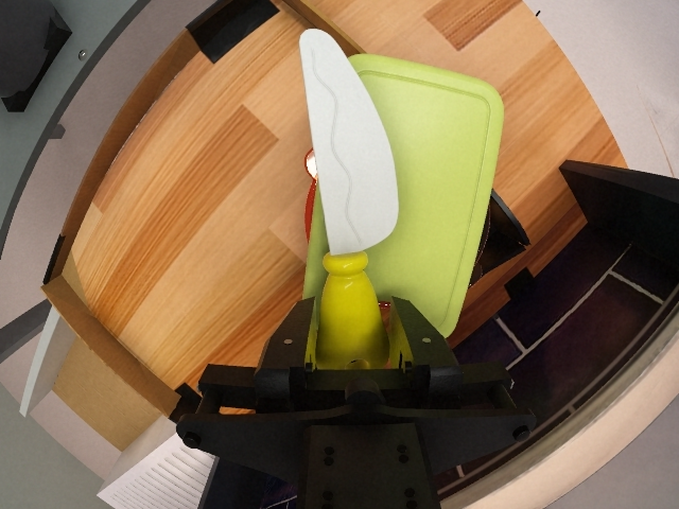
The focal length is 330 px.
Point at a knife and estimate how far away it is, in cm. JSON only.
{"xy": [358, 139], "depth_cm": 11.0}
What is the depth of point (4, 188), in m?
0.174
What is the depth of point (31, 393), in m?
0.286
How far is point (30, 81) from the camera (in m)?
0.139
